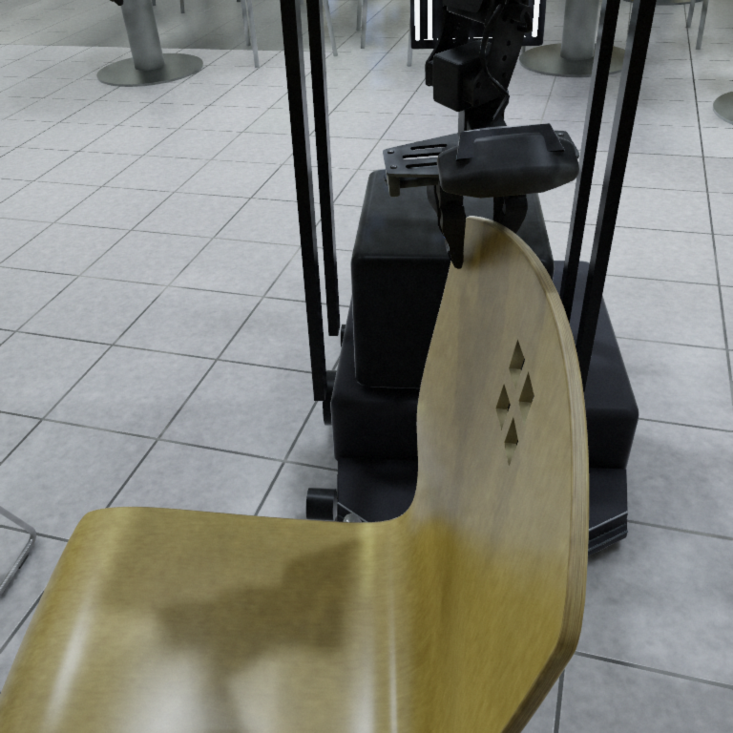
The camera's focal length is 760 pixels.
the wooden chair seen at (x=18, y=521) camera depth ... 5 feet
dist the wooden chair seen at (x=18, y=521) to the surface at (x=333, y=315) ... 2 feet
the surface at (x=622, y=387) camera depth ... 5 feet
camera-nearest of the surface at (x=333, y=315) and the surface at (x=216, y=235) ... the surface at (x=333, y=315)
